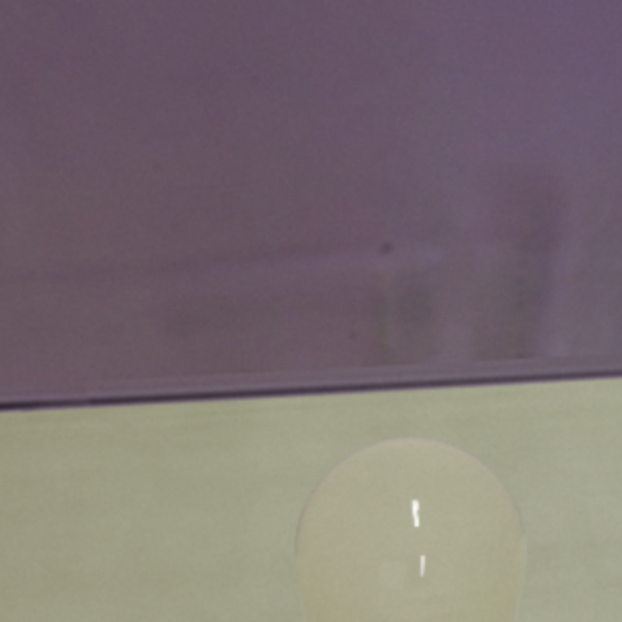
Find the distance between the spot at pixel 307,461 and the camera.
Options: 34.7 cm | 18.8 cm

34.7 cm

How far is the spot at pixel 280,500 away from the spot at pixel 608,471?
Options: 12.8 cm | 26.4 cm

12.8 cm

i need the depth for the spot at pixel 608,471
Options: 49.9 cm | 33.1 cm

33.1 cm

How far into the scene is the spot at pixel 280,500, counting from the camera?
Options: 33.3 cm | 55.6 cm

33.3 cm

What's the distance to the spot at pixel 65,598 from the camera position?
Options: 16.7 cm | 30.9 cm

30.9 cm

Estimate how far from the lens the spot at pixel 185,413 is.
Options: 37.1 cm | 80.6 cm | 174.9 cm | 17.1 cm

37.1 cm

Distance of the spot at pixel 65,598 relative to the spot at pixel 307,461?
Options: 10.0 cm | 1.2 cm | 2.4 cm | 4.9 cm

10.0 cm

